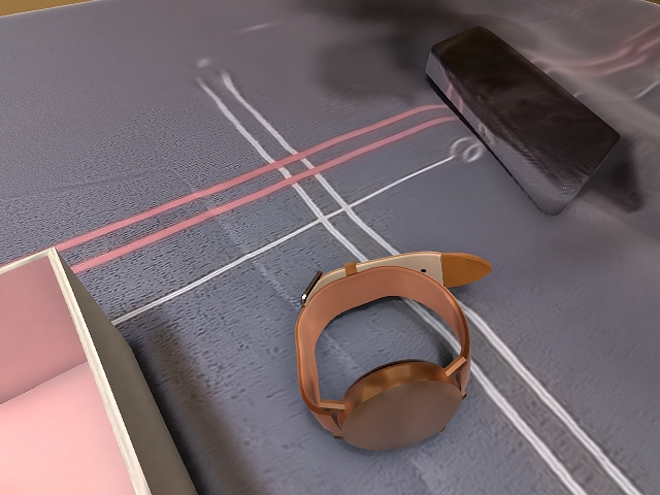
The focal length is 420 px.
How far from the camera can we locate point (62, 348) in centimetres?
12.5

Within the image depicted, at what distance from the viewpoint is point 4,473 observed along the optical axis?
0.114m

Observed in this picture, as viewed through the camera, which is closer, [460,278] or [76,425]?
[76,425]

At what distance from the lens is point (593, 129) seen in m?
0.222

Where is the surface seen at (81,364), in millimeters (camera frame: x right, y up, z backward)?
(-80, -38, -135)

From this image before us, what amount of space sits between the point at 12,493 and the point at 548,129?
26.1 centimetres

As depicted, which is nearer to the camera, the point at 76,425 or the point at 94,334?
the point at 94,334

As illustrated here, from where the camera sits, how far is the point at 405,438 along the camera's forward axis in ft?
0.407

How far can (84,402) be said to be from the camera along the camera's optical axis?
0.127 m

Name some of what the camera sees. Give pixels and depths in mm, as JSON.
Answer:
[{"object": "black phone", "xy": [565, 152], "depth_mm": 208}, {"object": "watch", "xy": [392, 405], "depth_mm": 109}]

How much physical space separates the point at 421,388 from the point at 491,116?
175 millimetres

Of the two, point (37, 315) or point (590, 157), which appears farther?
point (590, 157)

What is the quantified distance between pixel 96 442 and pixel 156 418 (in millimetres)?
19

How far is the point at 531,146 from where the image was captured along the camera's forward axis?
209 mm

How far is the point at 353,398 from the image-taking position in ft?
0.366

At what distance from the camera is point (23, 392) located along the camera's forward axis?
0.128 m

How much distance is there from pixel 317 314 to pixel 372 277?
24 millimetres

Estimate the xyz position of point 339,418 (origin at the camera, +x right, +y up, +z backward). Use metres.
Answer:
(0.003, -0.048, -0.116)
